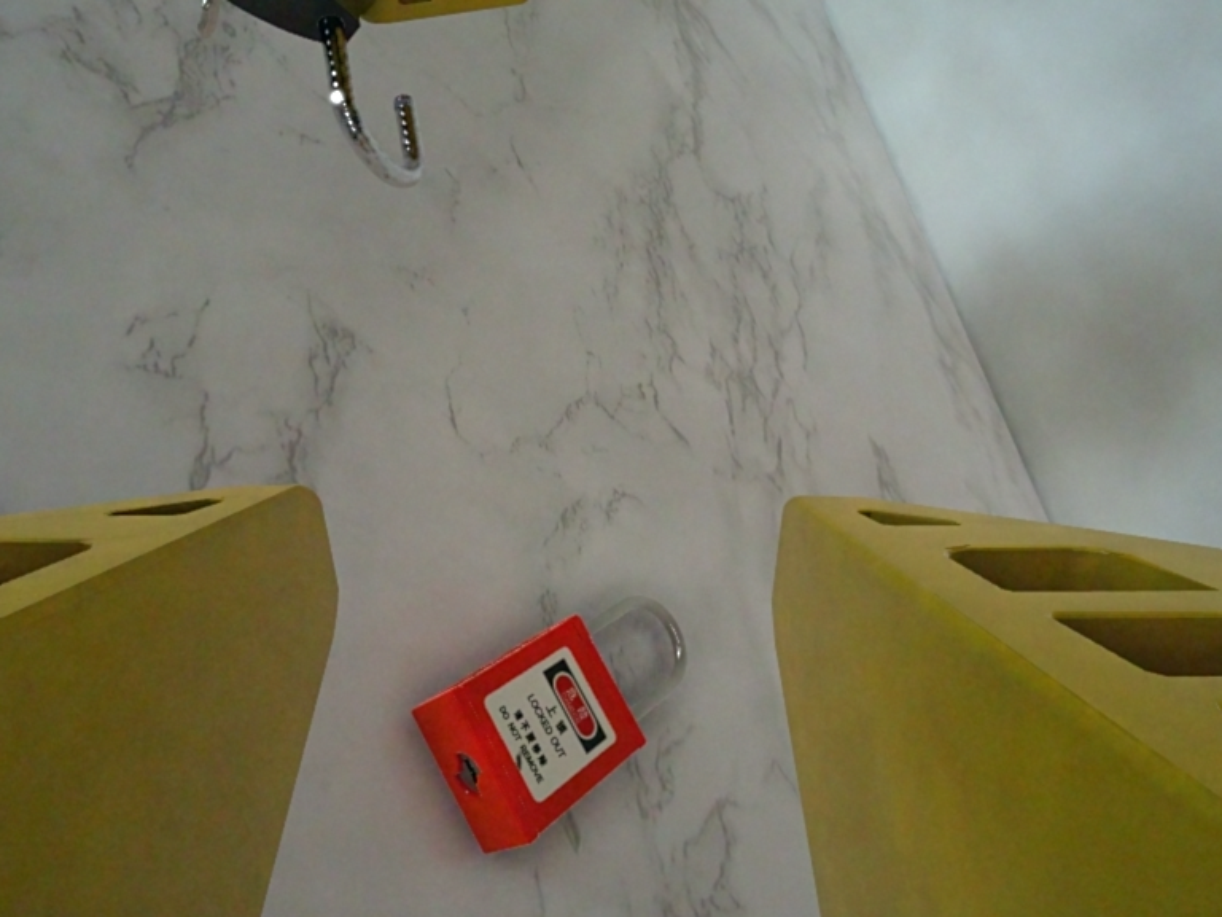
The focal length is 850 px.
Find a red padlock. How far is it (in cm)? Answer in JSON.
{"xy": [508, 764], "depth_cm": 19.5}
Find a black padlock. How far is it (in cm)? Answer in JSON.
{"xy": [341, 26], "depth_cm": 17.3}
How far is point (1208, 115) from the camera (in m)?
0.470
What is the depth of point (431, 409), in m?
0.253
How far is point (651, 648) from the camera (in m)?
0.266
